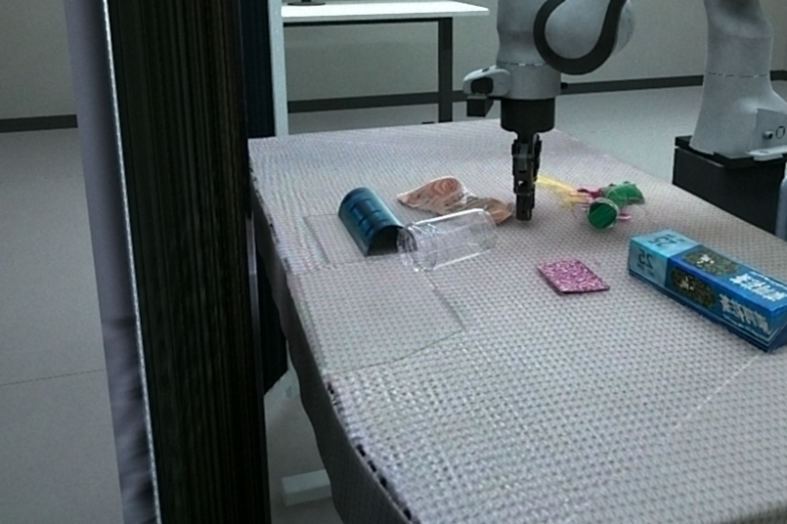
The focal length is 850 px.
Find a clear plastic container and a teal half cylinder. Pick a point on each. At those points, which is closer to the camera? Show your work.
Clear plastic container: pixel (431, 248), depth ≈ 98.5 cm
Teal half cylinder: pixel (361, 225), depth ≈ 109.4 cm
Comparison: 98.5 < 109.4
Closer: clear plastic container
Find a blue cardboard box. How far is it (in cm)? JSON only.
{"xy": [722, 288], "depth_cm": 85.6}
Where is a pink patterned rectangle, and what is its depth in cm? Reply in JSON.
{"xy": [575, 276], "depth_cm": 98.4}
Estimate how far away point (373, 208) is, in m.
1.114
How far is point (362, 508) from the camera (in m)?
0.663
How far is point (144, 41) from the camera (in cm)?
59.3
